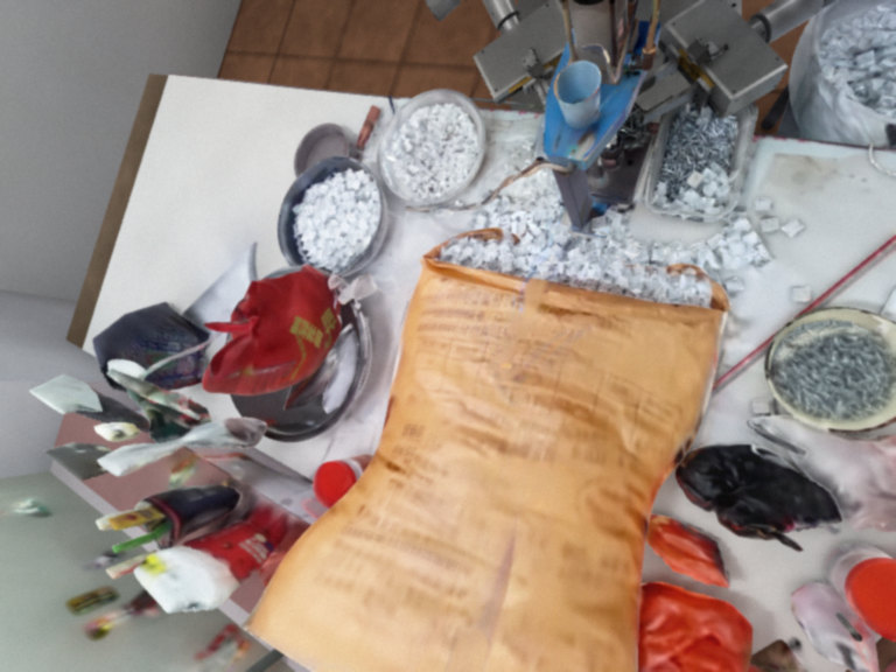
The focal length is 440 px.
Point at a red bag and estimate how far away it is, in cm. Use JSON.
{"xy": [287, 314], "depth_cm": 79.2}
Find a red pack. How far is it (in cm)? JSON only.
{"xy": [205, 587], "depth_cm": 64.2}
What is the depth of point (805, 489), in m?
0.613
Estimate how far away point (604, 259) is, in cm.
77.5
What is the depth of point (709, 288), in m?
0.712
